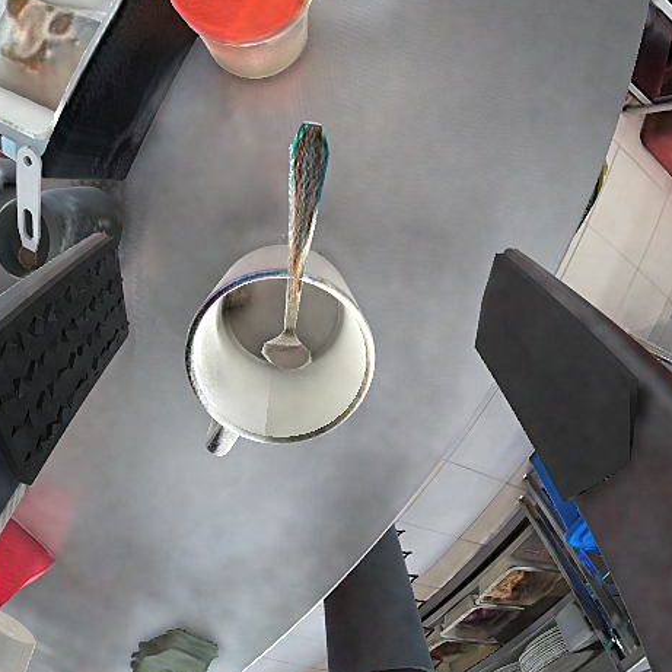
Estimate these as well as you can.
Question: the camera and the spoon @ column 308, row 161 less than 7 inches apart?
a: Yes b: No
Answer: a

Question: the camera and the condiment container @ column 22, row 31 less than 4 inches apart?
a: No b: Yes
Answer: a

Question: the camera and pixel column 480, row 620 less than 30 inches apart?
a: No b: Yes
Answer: a

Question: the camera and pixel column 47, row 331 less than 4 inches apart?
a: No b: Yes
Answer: b

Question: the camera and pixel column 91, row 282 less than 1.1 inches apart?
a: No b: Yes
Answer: a

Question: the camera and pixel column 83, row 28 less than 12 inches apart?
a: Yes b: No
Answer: a

